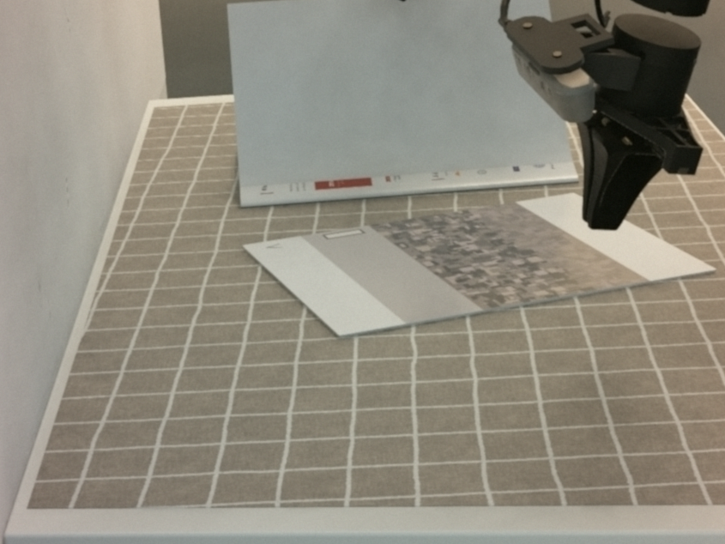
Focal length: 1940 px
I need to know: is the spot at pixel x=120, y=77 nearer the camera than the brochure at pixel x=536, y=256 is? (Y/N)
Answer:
N
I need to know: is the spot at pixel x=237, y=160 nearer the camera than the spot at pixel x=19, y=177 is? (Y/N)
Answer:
N
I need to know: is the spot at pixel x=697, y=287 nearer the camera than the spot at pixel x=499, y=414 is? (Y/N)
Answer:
N
